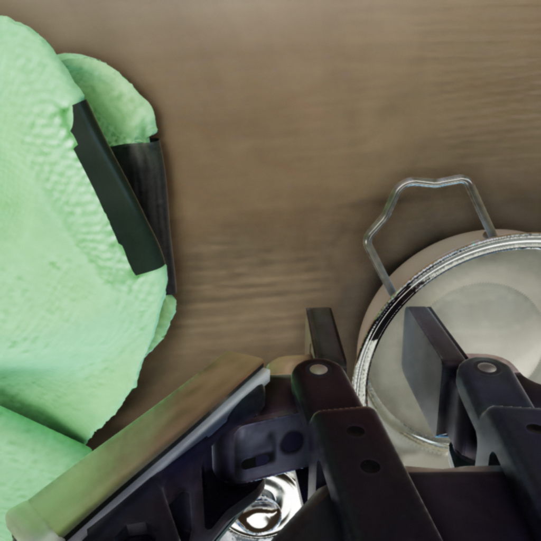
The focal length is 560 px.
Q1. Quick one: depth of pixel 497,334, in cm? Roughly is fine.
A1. 20 centimeters

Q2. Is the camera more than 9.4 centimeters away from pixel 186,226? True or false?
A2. true

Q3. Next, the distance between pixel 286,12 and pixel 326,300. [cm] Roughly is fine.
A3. 9 centimeters

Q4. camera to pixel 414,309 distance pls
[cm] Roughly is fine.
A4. 16 centimeters

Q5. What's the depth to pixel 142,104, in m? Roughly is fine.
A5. 0.17 meters

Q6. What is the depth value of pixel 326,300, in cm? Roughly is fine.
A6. 20 centimeters

